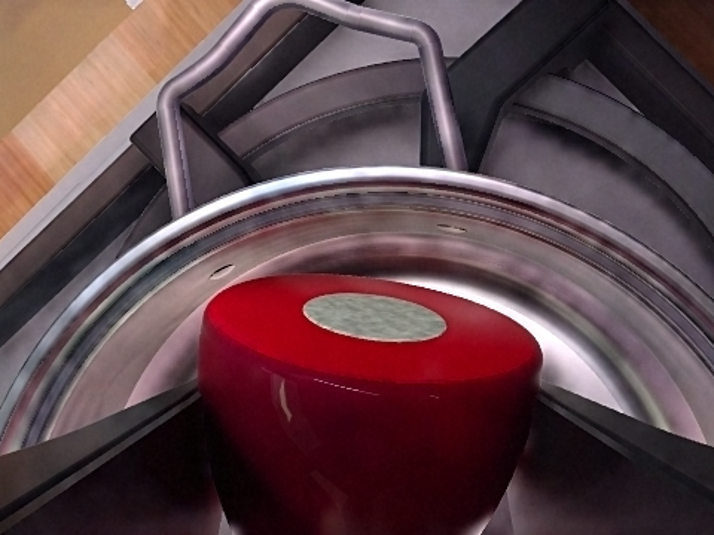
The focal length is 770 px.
| the red toy vegetable at pixel 409,454 distance from lens (mm) | 74 |
| camera range to the surface at 368,385 (mm) | 73 |
| farther item, the surface at 136,214 vs the surface at 512,486 | surface at 136,214 |
| viewer distance to the surface at 603,143 (mm) | 119 |
